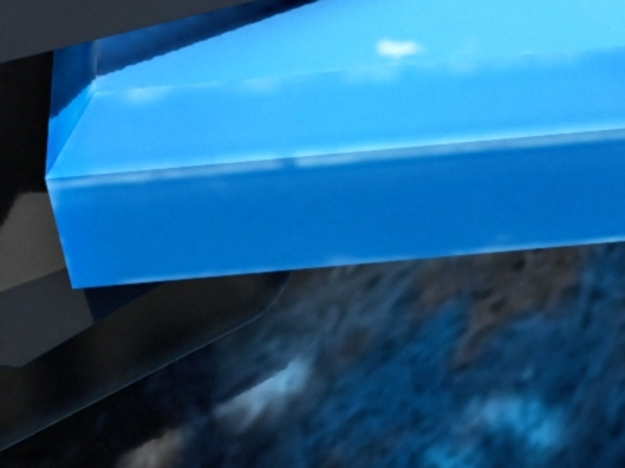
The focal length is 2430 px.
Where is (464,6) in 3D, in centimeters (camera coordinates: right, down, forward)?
(2.1, -3.1, 33.2)

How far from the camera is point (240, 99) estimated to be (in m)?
0.33

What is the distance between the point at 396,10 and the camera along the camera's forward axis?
0.33m

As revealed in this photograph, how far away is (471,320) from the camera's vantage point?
723mm

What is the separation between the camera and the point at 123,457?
2.568 feet

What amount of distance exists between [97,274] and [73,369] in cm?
36.5

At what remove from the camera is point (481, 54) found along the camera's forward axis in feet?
1.06

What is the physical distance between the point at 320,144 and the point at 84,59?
0.04 meters

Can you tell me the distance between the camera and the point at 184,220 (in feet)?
1.10

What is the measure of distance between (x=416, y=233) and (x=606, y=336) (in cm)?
34.9

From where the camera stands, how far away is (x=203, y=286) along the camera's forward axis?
0.69 m

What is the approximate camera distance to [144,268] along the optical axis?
0.34 metres

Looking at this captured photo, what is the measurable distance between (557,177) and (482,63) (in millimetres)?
19

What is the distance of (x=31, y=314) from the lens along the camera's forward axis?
0.35 metres

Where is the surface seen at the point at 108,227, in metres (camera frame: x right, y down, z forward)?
(-0.028, -0.001, 0.335)

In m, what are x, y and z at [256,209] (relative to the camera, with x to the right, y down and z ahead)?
(-0.008, -0.003, 0.333)
